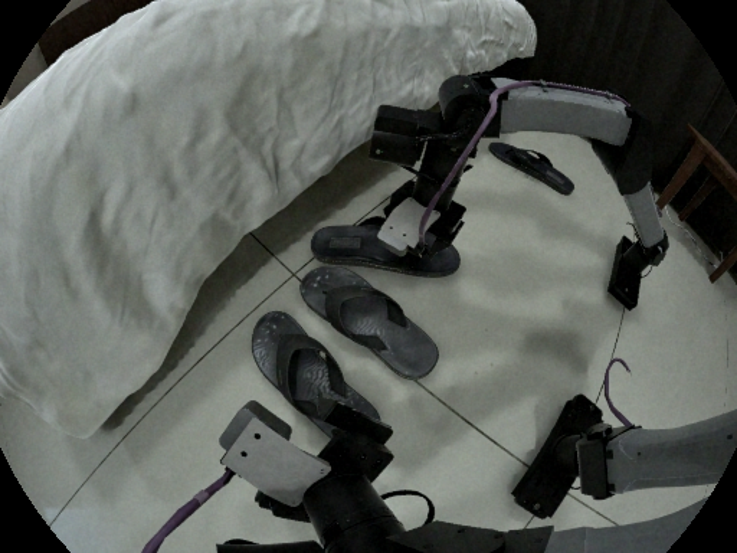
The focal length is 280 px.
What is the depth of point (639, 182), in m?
0.237
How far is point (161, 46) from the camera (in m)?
0.159
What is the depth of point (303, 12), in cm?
23.7
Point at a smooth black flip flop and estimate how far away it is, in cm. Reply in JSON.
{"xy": [553, 177], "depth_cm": 64.5}
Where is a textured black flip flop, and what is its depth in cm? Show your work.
Position in the image: (340, 290)
Edges: (354, 342), (388, 295)
Span in the image = √((388 - 354)² + (342 - 295)²) = 58 px
Actual span ≈ 8.9 cm
Distance = focal length · actual span / span in the image = 280 · 8.9 / 58 = 43.0 cm
